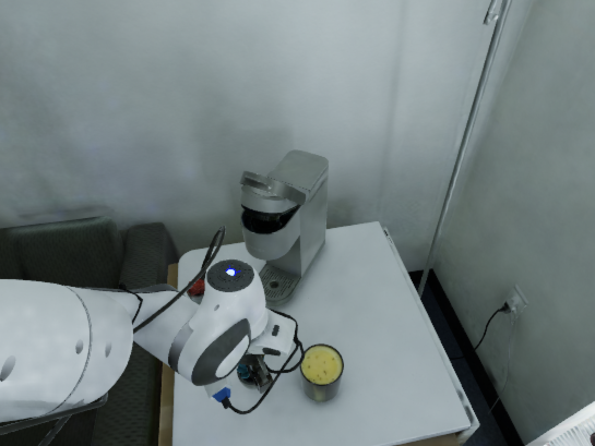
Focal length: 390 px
<question>Range to the dark candle jar @ [324, 364]?</question>
<answer>The camera depth at the dark candle jar @ [324, 364] is 776 millimetres.</answer>
<question>From the camera, how far is the spot at [55, 246]?</question>
<answer>The spot at [55, 246] is at a depth of 1073 millimetres.</answer>
<question>Distance of the gray coffee machine @ [274, 212] from the lens?</question>
<answer>The z-distance from the camera to the gray coffee machine @ [274, 212] is 757 millimetres.</answer>
